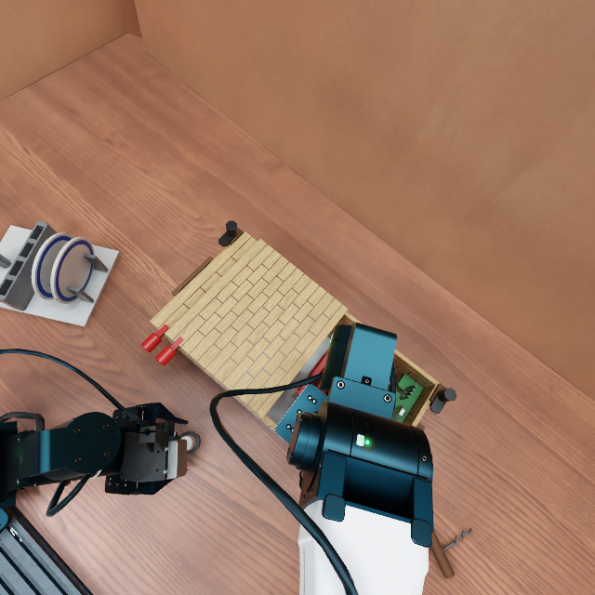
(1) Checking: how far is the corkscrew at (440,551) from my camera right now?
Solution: 0.514 meters
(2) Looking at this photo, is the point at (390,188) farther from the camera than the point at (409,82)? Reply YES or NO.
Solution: YES
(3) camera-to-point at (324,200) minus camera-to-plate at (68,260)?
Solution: 0.208 meters
